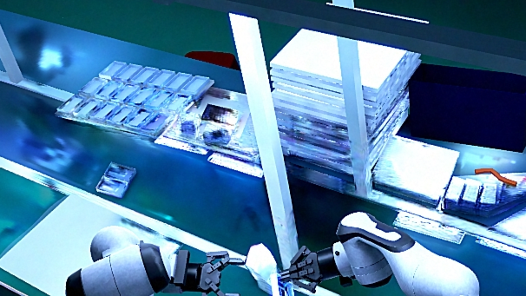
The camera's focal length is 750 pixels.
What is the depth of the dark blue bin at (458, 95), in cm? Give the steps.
Real size ≈ 27.5 cm
Opposite edges: (465, 143), (474, 69)
Apparent size = √((474 - 465)² + (143 - 69)²) = 75 px
Distance = focal length × real size / apparent size = 750 × 27.5 / 75 = 275.0 cm
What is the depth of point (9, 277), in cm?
252.0
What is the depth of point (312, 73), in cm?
244.2
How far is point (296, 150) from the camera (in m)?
2.748
